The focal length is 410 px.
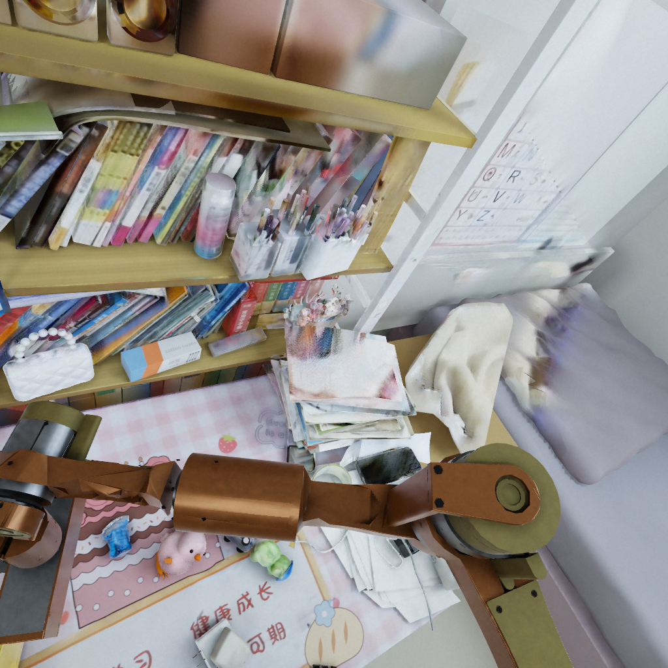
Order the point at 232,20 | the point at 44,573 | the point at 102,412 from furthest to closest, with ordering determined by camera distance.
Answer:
the point at 102,412, the point at 232,20, the point at 44,573

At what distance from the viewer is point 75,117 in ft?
1.471

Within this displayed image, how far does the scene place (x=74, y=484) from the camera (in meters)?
0.316

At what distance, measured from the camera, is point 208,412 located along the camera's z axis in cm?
85.7

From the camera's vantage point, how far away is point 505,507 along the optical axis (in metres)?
0.228

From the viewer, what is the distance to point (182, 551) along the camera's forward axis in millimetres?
633

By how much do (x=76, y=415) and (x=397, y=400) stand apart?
664mm

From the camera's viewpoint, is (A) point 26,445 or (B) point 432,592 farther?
(B) point 432,592

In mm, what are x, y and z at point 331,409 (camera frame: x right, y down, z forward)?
(-5, 152, 825)

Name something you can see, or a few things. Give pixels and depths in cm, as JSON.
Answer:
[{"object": "pink plush chick", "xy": [184, 550], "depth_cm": 63.3}, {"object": "leaning book", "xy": [57, 232], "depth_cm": 56.0}, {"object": "clear pen pot", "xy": [289, 232], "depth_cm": 64.4}, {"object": "stacked workbooks", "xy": [373, 381], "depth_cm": 90.6}, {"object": "beige cloth", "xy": [451, 388], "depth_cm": 117.5}]

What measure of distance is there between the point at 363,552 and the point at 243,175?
70.5cm

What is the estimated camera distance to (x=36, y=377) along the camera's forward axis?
2.216 ft

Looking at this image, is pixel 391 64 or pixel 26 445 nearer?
pixel 26 445

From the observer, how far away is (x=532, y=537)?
8.80 inches

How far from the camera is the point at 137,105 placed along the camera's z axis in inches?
18.33

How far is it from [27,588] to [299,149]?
24.64 inches

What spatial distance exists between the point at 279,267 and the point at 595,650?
1446 mm

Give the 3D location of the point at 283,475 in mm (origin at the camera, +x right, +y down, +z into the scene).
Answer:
(-40, 111, 321)
